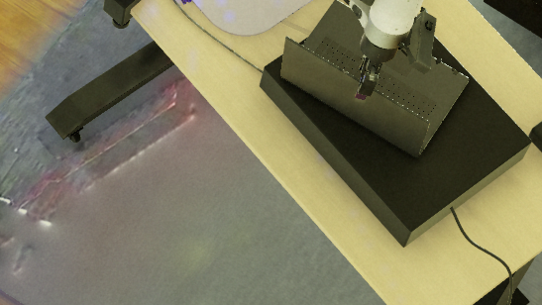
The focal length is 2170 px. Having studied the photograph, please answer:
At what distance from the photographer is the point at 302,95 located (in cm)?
460.3

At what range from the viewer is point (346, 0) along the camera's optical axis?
477.4 centimetres

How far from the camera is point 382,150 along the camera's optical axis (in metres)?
4.57

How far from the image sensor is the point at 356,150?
14.971ft

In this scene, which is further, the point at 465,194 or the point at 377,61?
the point at 465,194

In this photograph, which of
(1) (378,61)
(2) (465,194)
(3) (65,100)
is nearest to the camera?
(1) (378,61)

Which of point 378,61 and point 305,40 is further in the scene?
point 305,40

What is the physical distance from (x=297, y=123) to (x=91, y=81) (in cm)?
104.5

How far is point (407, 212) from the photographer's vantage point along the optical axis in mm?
4515

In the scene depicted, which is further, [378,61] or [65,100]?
[65,100]

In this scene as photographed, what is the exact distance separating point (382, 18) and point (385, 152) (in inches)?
18.68

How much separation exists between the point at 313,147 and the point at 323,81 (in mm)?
219

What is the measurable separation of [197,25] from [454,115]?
1.956 ft

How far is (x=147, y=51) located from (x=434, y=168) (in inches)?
49.85

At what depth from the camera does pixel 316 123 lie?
457.8 centimetres

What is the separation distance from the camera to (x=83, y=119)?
549.8cm

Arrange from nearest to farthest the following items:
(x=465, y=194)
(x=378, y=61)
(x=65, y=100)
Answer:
(x=378, y=61)
(x=465, y=194)
(x=65, y=100)

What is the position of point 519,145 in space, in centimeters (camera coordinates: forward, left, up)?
(462.1, -52.9, 1.6)

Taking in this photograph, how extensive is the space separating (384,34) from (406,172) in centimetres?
45.6

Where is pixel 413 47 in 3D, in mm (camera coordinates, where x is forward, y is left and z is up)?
(4246, -279, 206)

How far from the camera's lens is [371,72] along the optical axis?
4.28 meters

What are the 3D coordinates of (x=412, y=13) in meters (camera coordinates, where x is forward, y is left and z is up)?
(4.150, -0.271, 0.266)

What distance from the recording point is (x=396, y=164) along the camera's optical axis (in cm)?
456.0
